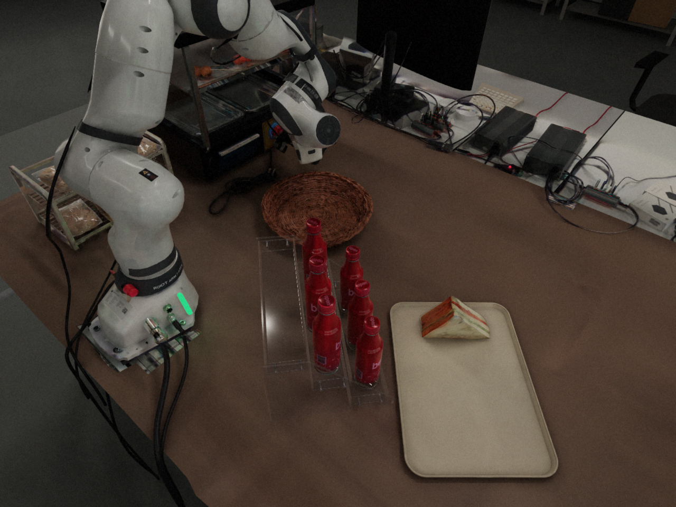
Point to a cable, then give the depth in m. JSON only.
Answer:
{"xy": [158, 463], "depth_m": 0.810}

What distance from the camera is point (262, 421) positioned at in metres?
0.859

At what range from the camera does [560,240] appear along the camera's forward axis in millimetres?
1226

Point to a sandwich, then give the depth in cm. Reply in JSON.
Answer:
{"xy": [440, 322], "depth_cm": 94.0}

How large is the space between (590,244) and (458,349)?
52.8cm

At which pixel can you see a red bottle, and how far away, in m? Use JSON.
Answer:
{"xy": [322, 345], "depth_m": 0.772}

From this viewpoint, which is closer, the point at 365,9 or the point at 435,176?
the point at 435,176

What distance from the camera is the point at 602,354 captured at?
975 millimetres

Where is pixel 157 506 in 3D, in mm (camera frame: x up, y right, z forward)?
(-784, -561, 1431)

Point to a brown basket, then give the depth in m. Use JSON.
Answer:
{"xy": [338, 221], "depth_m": 1.240}

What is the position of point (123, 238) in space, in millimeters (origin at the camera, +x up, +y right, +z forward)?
(25, -372, 800)

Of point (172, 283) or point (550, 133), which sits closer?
point (172, 283)

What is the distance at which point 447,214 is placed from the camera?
4.240 feet

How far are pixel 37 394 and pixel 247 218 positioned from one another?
3.710 ft

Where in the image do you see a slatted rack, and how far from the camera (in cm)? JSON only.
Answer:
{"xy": [19, 174], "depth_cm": 108.7}

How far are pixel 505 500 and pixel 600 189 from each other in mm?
980

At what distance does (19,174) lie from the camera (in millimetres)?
1089

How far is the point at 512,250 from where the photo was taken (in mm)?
1194

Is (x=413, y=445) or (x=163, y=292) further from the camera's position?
(x=163, y=292)

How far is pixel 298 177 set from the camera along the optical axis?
1309 millimetres

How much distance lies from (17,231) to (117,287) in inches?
21.06

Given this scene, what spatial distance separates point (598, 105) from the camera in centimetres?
179.3
